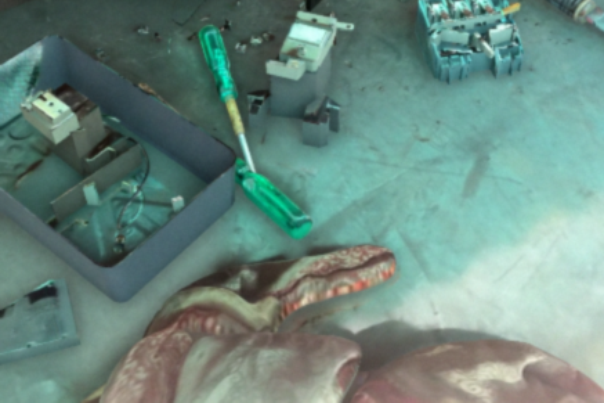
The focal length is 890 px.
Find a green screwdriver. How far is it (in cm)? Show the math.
Position in the image: (293, 215)
Endpoints: (259, 208), (278, 188)
Size in pixels = sqrt((278 - 259)^2 + (208 - 188)^2) = 28 px
Real size: about 2.2 cm
Distance = focal length * real size / size in pixels = 890 * 2.2 / 28 = 69.9 cm
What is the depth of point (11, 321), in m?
0.644
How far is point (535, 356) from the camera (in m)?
0.612
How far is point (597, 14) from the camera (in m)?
0.891
